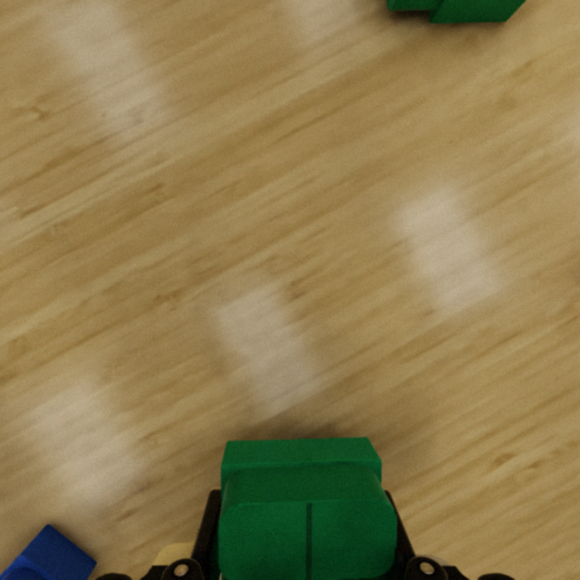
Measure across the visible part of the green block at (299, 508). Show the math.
Real size ≈ 5.7 cm
Edges: (221, 508), (393, 508)
Size in the image = 393 - 221 = 172 px
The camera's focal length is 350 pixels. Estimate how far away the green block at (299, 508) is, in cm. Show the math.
Distance = focal length × real size / size in the image = 350 × 5.7 / 172 = 11.6 cm
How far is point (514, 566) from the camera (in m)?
0.187
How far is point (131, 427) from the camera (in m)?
0.171
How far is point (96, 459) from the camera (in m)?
0.171
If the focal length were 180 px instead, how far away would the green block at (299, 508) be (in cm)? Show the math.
Distance = focal length × real size / size in the image = 180 × 5.7 / 172 = 6.0 cm
